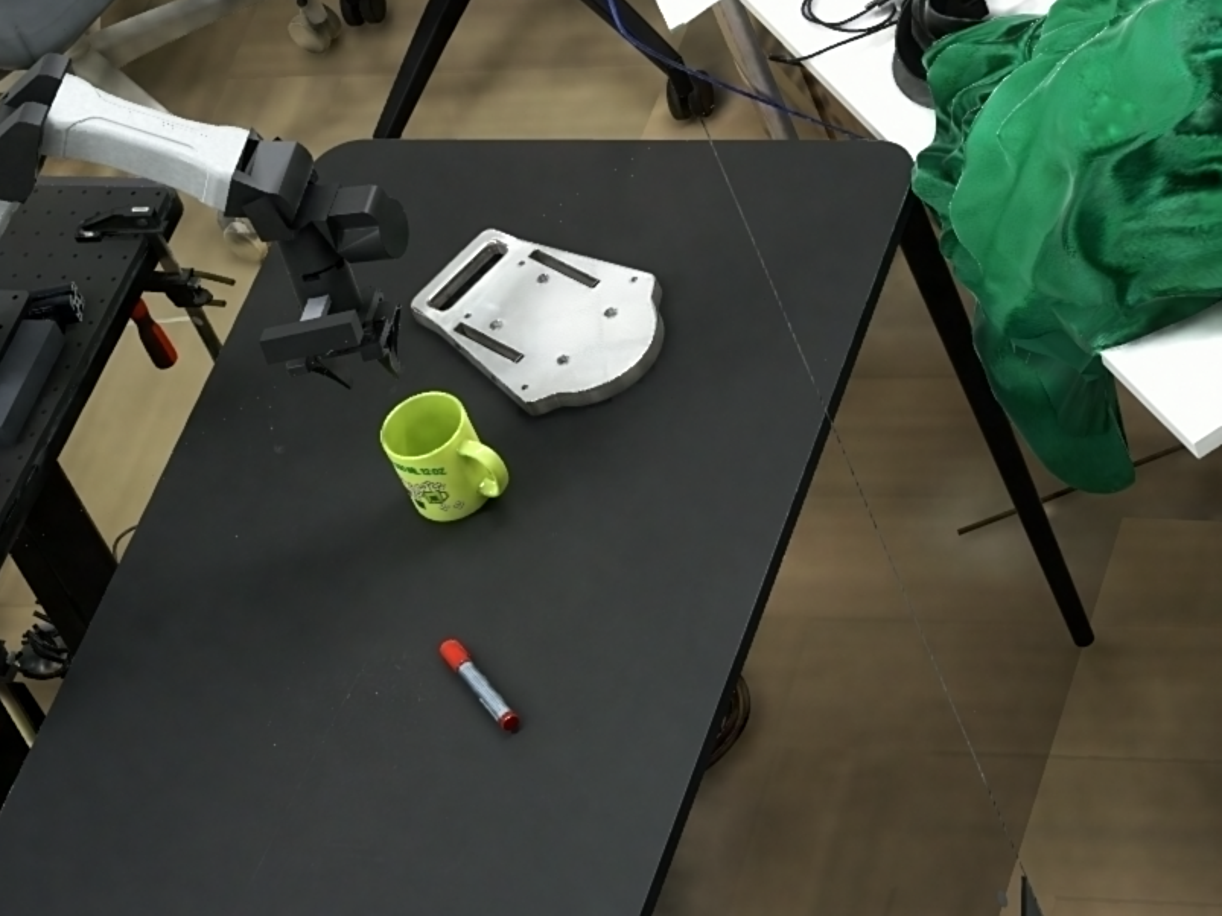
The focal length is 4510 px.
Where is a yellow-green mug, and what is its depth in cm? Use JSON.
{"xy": [432, 429], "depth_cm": 438.0}
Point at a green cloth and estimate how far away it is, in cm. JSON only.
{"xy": [1062, 206], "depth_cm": 423.5}
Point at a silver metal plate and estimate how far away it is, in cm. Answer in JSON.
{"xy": [547, 337], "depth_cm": 445.4}
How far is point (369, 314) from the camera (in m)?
4.21
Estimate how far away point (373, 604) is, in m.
4.32
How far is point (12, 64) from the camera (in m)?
5.63
